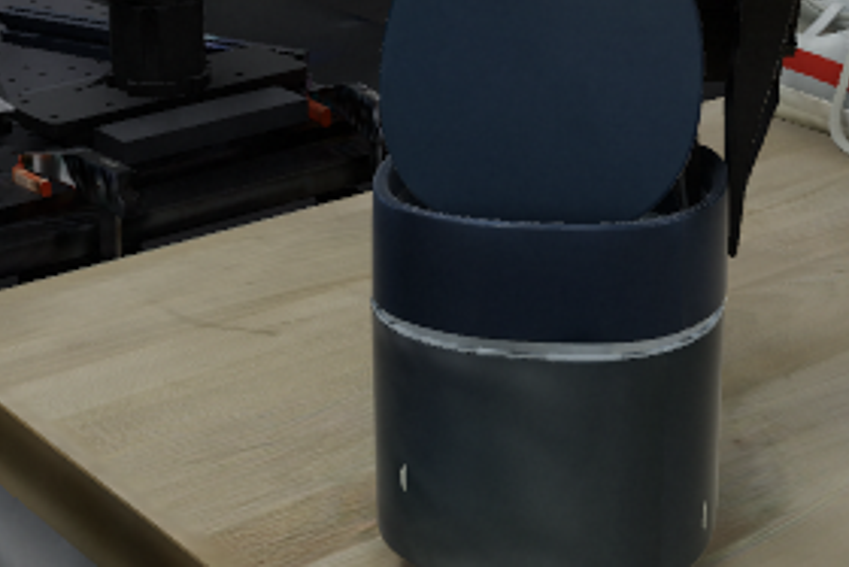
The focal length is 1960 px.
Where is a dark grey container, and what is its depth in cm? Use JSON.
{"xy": [638, 459], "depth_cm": 69.8}
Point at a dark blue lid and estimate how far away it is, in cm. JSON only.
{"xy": [532, 147], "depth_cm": 69.1}
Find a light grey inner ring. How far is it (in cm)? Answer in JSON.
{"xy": [656, 344], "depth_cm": 69.1}
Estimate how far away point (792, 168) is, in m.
1.162
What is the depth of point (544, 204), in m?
0.688
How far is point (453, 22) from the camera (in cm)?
70.2
